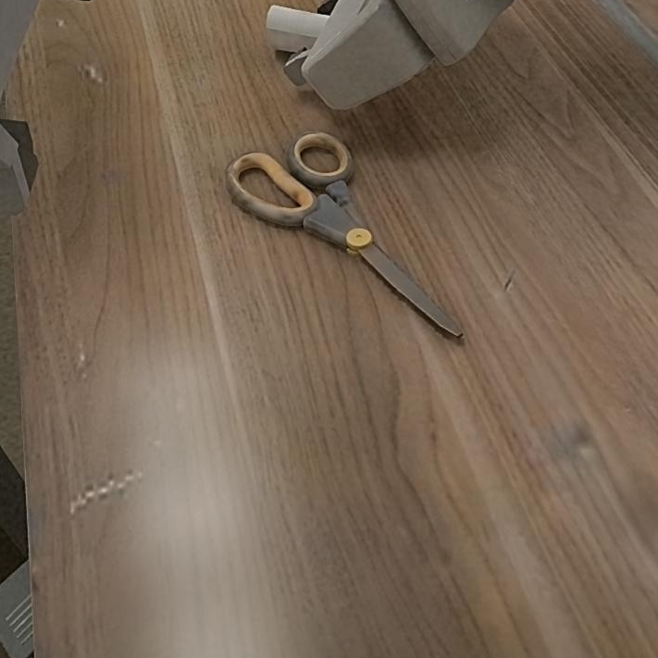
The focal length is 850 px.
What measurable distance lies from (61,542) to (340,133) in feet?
1.068

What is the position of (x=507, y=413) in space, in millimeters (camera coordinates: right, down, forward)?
(92, 43, 436)

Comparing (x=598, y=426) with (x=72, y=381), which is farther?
(x=72, y=381)

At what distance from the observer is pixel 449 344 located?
0.466 meters

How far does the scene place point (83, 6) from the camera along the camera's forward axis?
705mm

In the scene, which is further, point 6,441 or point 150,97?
point 6,441

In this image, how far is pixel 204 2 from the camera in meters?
0.700

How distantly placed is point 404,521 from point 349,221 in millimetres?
195

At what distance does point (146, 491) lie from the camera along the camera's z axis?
1.374ft

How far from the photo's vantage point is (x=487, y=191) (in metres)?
0.542

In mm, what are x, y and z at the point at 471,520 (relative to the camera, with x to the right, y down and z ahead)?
(67, 91, 400)

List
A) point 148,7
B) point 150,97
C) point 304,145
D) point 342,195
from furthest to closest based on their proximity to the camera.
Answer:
point 148,7 > point 150,97 > point 304,145 > point 342,195

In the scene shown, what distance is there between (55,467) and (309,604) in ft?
0.487

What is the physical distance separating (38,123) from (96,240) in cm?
13.4

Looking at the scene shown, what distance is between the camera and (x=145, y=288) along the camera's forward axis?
1.655 ft

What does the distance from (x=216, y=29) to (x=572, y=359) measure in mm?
399

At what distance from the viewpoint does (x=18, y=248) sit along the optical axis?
20.89 inches

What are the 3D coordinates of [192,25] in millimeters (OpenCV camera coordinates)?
(-107, -240, 679)

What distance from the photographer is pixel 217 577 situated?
38.9 centimetres

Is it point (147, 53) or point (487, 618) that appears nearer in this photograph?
point (487, 618)

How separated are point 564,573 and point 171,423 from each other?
207 mm

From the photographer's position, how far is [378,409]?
0.442 m

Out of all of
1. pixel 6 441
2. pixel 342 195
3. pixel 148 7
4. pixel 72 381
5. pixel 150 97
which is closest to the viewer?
pixel 72 381
